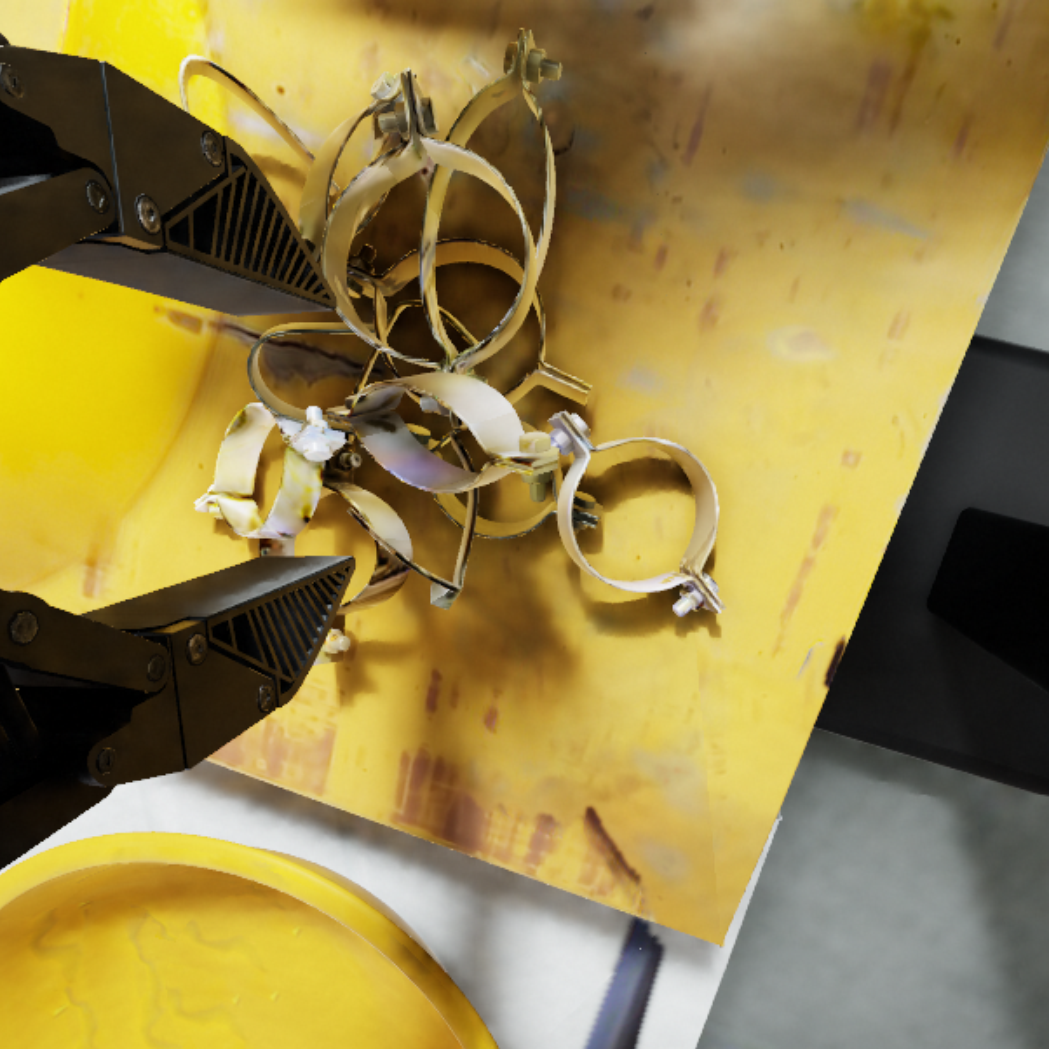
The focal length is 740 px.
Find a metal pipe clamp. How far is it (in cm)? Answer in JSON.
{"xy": [692, 577], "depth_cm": 30.0}
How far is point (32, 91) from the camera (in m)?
0.095
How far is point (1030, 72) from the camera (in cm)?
27.3
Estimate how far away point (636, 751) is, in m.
0.341
